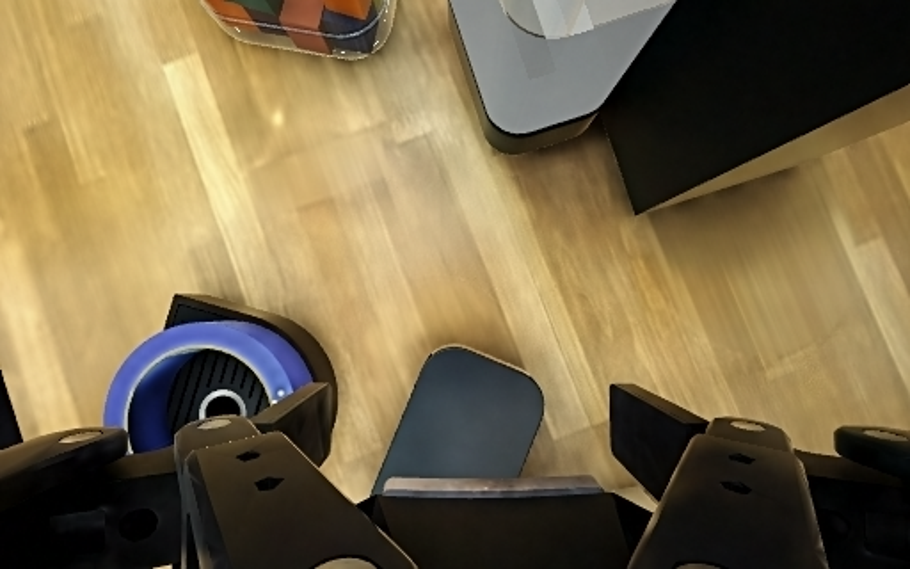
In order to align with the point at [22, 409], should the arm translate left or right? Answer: left
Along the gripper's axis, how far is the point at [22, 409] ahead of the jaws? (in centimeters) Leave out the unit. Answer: 12.4
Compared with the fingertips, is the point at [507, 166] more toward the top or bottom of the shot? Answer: top
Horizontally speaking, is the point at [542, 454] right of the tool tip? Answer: yep
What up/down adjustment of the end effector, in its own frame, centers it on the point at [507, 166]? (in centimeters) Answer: 12.7 up
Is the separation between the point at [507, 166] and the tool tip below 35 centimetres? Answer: yep
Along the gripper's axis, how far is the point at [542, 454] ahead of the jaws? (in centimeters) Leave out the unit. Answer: 11.8
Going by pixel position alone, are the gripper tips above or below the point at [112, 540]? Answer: above
